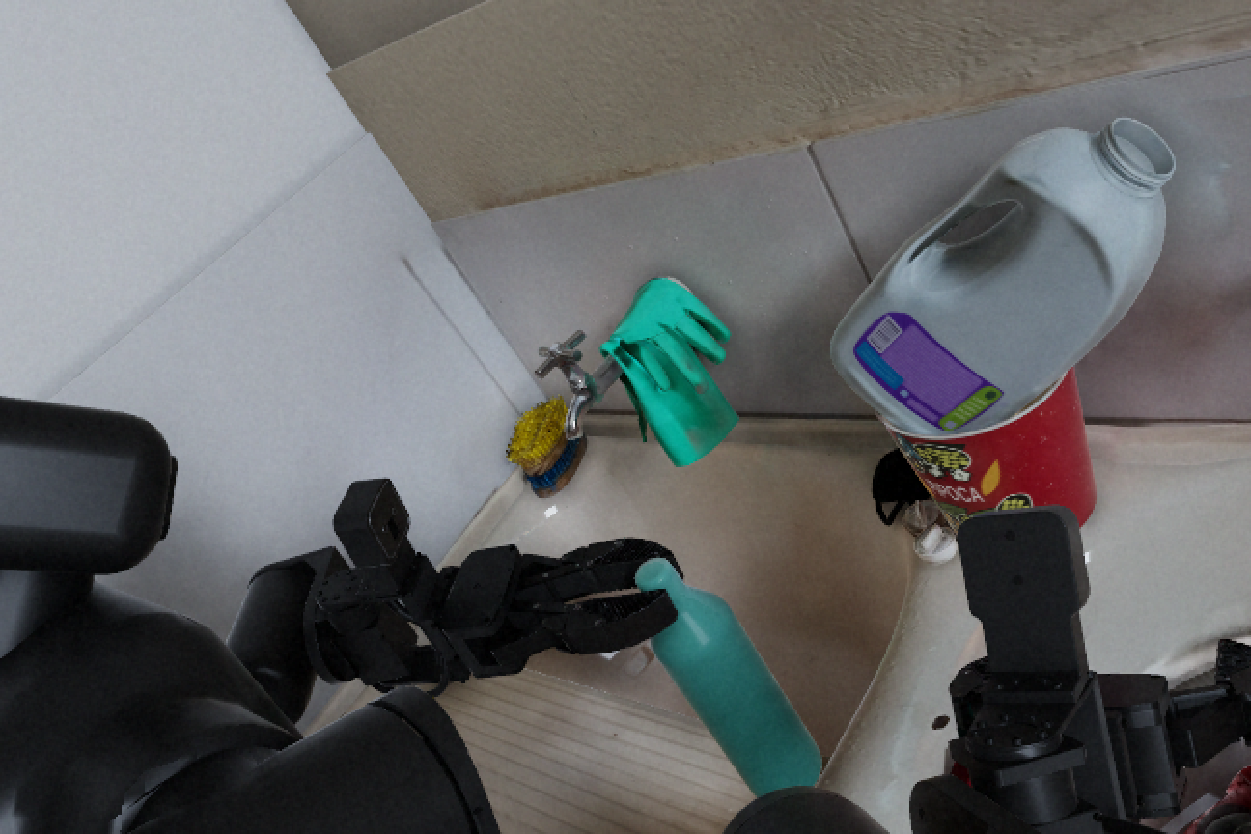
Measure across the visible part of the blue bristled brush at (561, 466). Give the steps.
Real size ≈ 9.3 cm
Opposite edges: (532, 490), (586, 448)
Size in the image = √((586 − 532)² + (490 − 448)²) = 68 px
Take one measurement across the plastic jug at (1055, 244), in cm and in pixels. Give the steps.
Real size ≈ 28.1 cm
Opposite edges: (872, 407), (1167, 146)
Size in the image = √((1167 − 872)² + (407 − 146)²) = 394 px
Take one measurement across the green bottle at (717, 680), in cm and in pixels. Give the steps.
Real size ≈ 6.2 cm
Opposite edges: (686, 700), (759, 654)
Size in the image = √((759 − 686)² + (700 − 654)²) = 86 px
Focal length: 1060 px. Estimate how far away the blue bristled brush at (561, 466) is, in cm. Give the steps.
Depth = focal length × real size / size in the image = 1060 × 9.3 / 68 = 145.0 cm
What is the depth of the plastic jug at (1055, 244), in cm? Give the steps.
Depth = focal length × real size / size in the image = 1060 × 28.1 / 394 = 75.6 cm
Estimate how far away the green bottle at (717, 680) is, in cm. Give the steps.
Depth = focal length × real size / size in the image = 1060 × 6.2 / 86 = 76.4 cm
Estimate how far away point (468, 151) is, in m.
1.183
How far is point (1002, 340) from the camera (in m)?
0.769
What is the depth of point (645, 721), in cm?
108.9
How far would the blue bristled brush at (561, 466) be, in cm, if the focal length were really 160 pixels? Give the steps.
Depth = focal length × real size / size in the image = 160 × 9.3 / 68 = 21.9 cm
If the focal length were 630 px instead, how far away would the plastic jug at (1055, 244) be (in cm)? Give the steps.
Depth = focal length × real size / size in the image = 630 × 28.1 / 394 = 44.9 cm
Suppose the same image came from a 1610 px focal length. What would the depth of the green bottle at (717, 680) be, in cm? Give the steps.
Depth = focal length × real size / size in the image = 1610 × 6.2 / 86 = 116.1 cm
